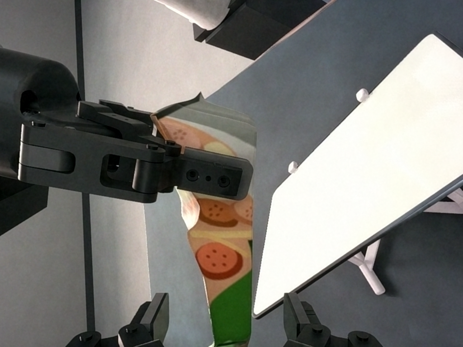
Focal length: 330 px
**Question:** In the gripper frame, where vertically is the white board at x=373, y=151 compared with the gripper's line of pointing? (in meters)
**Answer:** 0.091 m up

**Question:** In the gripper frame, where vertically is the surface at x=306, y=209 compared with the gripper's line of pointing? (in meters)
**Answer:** 0.023 m up

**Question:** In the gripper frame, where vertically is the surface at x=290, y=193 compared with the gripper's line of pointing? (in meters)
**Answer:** 0.032 m up

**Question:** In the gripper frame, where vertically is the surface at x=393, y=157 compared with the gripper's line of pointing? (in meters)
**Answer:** 0.087 m up

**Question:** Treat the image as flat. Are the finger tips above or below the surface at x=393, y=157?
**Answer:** below

